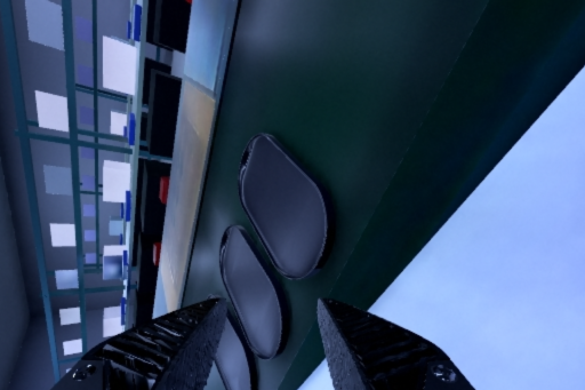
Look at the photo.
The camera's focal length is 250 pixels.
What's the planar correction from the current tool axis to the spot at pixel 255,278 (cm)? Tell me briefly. It's 2.5 cm to the left and 6.0 cm down.
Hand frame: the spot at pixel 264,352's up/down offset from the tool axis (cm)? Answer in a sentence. The up/down move of the end effector in its own frame that lines it up with the spot at pixel 264,352 is 12.6 cm down.
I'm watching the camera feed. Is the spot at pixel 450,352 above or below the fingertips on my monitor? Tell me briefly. The spot at pixel 450,352 appears below the fingertips in the photo.
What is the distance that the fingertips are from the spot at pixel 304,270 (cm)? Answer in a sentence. The distance separating the spot at pixel 304,270 from the fingertips is 9.4 cm.
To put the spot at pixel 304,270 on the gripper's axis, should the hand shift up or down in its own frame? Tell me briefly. Shift down.
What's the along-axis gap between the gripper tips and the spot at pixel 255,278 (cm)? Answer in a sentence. In the gripper's forward direction, the gap from the tips to the spot at pixel 255,278 measures 15.5 cm.
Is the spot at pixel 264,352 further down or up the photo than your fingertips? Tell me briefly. The spot at pixel 264,352 is further down in the photo.
